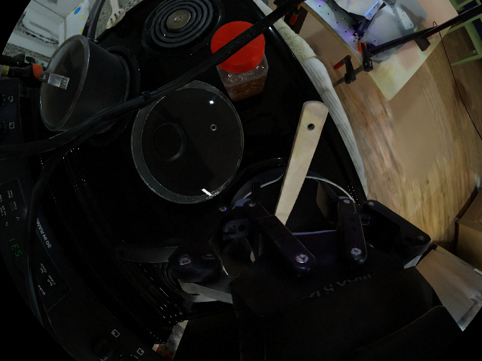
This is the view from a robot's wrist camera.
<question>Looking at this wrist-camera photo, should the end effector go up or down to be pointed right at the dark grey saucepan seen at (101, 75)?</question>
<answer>Up.</answer>
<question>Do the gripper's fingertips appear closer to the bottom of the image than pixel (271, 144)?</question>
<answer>Yes.</answer>
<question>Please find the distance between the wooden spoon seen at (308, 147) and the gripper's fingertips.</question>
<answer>About 0.049 m.</answer>
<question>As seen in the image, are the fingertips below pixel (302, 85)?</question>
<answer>Yes.</answer>
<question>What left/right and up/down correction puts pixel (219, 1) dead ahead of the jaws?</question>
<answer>It needs 0.102 m left and 0.308 m up.</answer>
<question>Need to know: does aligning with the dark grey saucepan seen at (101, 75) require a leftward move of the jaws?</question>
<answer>Yes</answer>
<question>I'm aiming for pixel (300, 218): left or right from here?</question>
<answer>Right, I think.</answer>
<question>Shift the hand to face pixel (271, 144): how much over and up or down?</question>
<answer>Jog 0.001 m left and 0.010 m up.</answer>
